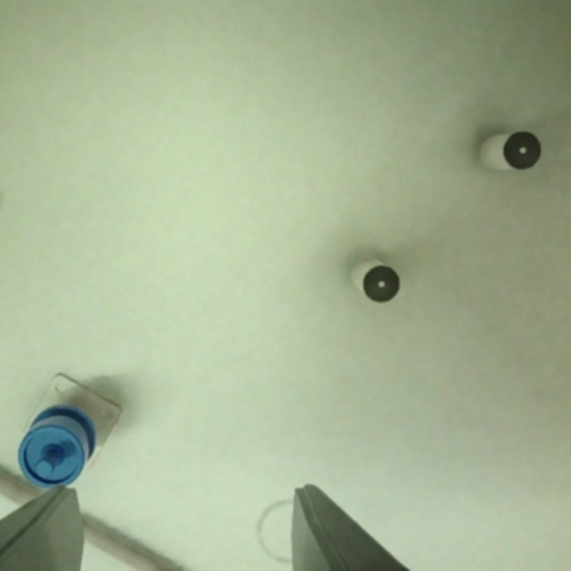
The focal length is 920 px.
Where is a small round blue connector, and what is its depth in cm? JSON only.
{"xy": [50, 446], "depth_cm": 18.9}
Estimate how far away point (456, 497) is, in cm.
21.7
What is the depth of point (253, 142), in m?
0.207
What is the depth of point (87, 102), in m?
0.206
